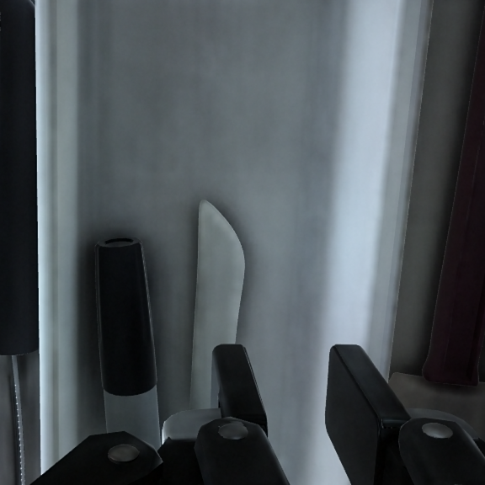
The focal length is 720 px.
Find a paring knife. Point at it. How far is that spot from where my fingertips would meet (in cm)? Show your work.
Where the fingertips would meet: pixel (283, 386), depth: about 16.8 cm
Paring knife: pixel (227, 249), depth: about 24.1 cm
Forward = object depth - fingertip depth = 24.1 - 16.8 = 7.3 cm
Right of the fingertips: about -0.7 cm
Down from the fingertips: about -3.1 cm
Total distance = sqrt(forward^2 + right^2 + down^2) = sqrt(7.3^2 + (-0.7)^2 + (-3.1)^2) = 8.0 cm
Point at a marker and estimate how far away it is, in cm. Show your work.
Pixel: (121, 363)
Edge pixels: (99, 346), (154, 342)
Apparent size = sqrt((154 - 99)^2 + (346 - 342)^2) = 55 px
True size: about 1.8 cm
Distance = focal length * true size / apparent size = 720 * 1.8 / 55 = 23.6 cm
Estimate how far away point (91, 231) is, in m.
0.244
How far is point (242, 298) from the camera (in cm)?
25.3
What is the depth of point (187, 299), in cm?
25.2
